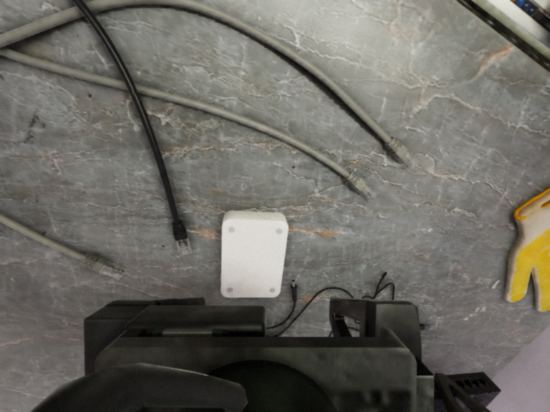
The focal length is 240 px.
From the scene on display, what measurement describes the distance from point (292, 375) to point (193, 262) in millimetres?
233

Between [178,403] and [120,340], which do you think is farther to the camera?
[120,340]

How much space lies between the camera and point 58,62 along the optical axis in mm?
198

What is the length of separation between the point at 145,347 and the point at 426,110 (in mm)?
293

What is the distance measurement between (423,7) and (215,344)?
29.5cm

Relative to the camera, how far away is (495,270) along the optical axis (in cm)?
34.1

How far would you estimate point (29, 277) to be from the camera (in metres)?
0.269

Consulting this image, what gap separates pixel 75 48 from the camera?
19.6 cm

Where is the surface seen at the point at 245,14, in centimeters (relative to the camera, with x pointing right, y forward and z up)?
(-2.4, 19.9, 15.8)

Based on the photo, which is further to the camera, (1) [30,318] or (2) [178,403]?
(1) [30,318]

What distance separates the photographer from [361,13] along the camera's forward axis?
0.207 m

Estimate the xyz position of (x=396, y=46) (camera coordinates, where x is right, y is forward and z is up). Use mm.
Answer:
(110, 220, 145)

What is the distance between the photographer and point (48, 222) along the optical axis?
0.812 ft

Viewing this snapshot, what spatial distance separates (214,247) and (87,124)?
0.168 metres

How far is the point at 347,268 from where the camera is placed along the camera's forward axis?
0.311 metres

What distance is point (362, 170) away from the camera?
0.262m

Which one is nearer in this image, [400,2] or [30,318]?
[400,2]
